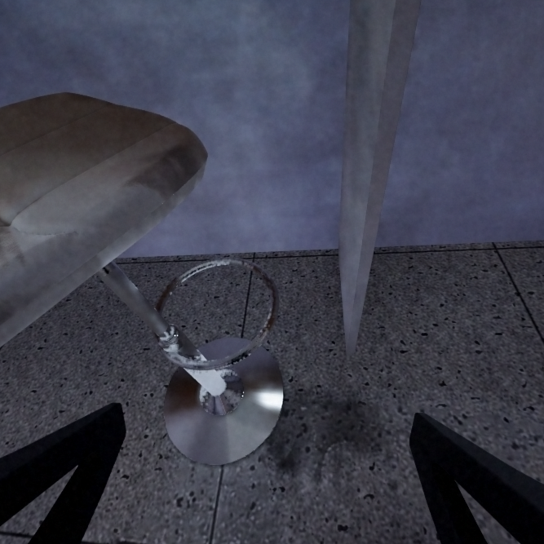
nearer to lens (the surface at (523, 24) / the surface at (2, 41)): the surface at (523, 24)
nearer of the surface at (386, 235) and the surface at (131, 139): the surface at (131, 139)
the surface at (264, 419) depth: 851 mm
